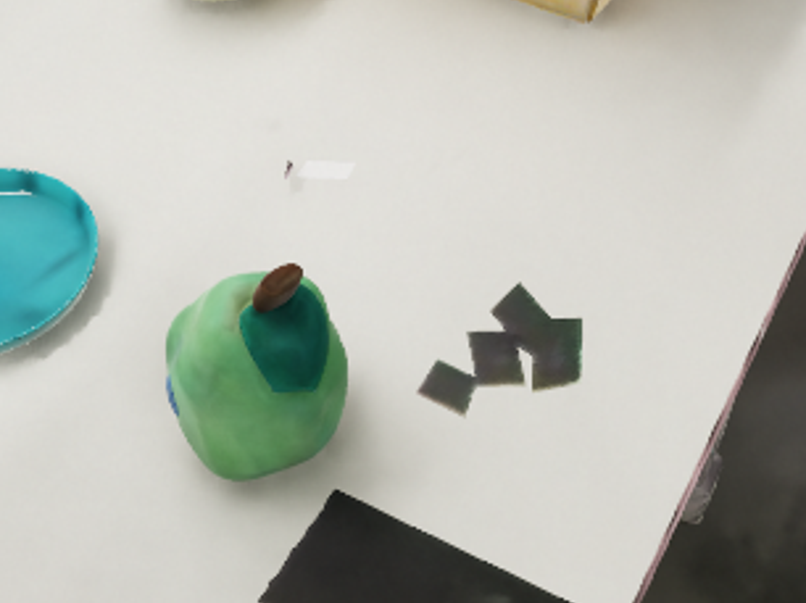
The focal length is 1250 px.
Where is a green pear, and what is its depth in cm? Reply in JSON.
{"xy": [243, 356], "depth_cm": 38.5}
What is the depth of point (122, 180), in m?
0.535
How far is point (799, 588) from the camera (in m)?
1.227
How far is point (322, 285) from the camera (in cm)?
49.2
